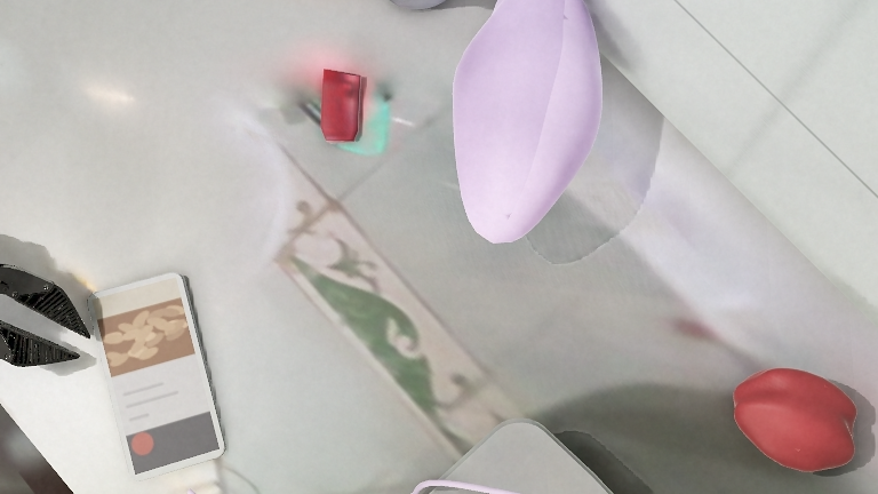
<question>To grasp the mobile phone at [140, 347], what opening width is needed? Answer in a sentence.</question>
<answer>The mobile phone at [140, 347] measures 8.5cm across.</answer>
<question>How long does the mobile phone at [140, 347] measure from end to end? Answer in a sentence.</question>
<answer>The estimate for the length of the mobile phone at [140, 347] is 16.3cm.</answer>
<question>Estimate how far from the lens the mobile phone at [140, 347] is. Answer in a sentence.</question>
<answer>Along the camera's viewing axis, the mobile phone at [140, 347] is 103.9cm out.</answer>
